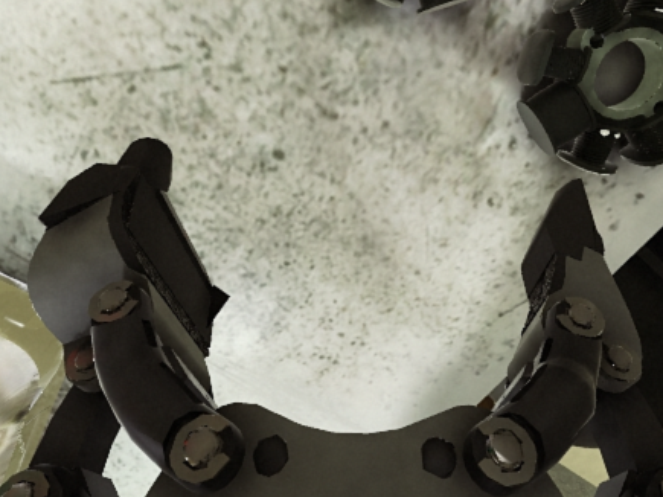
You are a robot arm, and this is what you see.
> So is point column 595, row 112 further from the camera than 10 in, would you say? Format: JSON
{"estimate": false}
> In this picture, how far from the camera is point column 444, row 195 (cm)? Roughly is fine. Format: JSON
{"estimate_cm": 21}
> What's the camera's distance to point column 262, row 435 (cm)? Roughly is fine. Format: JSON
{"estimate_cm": 7}
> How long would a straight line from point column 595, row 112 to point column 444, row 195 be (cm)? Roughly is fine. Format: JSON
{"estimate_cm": 8}
